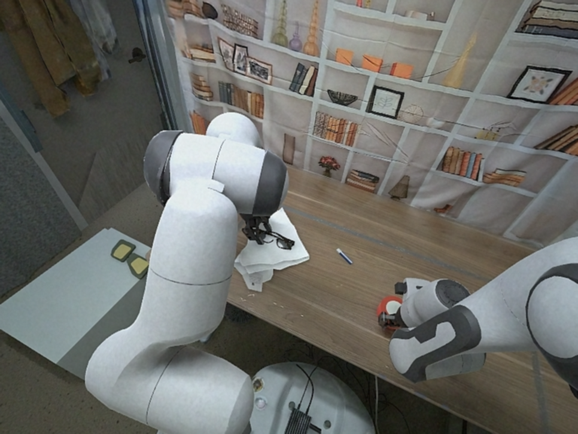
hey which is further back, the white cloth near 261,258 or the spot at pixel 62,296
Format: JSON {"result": "spot at pixel 62,296"}
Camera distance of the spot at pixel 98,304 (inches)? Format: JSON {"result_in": 56.6}
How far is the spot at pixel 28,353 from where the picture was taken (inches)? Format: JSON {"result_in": 60.4}
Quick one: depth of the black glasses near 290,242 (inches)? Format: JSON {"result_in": 41.5}
